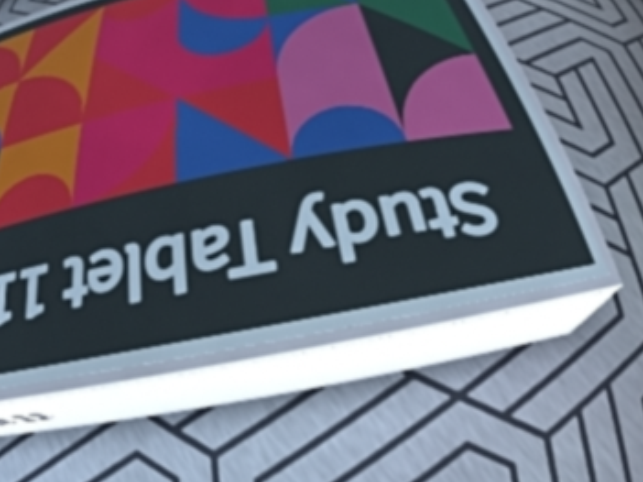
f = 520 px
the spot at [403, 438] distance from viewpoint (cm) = 14.4
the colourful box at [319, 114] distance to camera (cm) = 15.1
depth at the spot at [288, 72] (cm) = 16.1
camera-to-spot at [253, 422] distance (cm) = 14.9
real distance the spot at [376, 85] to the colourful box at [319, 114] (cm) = 2.1
